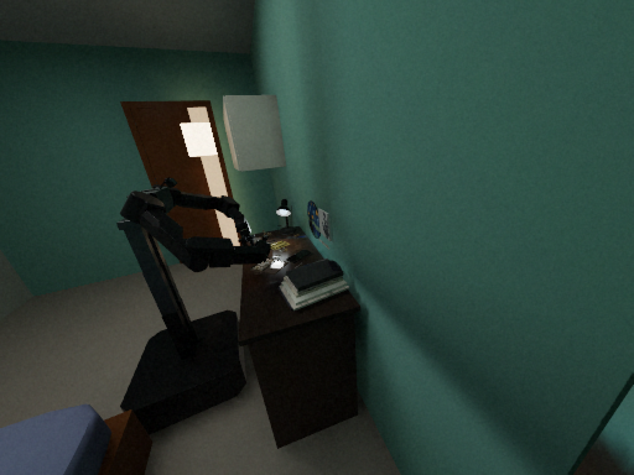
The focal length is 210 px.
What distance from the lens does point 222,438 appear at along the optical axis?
3.763 feet

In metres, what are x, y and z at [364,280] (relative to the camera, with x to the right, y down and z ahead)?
(0.203, 0.182, 0.911)

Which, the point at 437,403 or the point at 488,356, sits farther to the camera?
the point at 437,403

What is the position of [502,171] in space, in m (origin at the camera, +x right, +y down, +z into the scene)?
(0.300, -0.107, 0.346)

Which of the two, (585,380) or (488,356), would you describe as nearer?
(585,380)

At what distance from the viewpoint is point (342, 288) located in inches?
38.60

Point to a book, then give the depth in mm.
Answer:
(311,276), 979 mm

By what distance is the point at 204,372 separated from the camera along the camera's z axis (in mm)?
1256

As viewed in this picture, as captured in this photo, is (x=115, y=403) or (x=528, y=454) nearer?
(x=528, y=454)

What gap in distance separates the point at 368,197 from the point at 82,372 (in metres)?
2.426

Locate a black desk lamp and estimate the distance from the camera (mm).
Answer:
(280, 212), 1698 mm

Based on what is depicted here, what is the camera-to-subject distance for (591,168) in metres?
0.257

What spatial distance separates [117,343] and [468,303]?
102.86 inches

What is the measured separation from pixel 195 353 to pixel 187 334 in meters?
0.153

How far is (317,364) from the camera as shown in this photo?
0.966 m

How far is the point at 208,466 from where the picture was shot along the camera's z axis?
104.5 centimetres

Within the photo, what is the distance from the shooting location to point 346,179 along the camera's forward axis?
887mm

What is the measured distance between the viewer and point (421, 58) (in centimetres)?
44.3

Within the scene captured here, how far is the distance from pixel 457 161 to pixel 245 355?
178.8cm
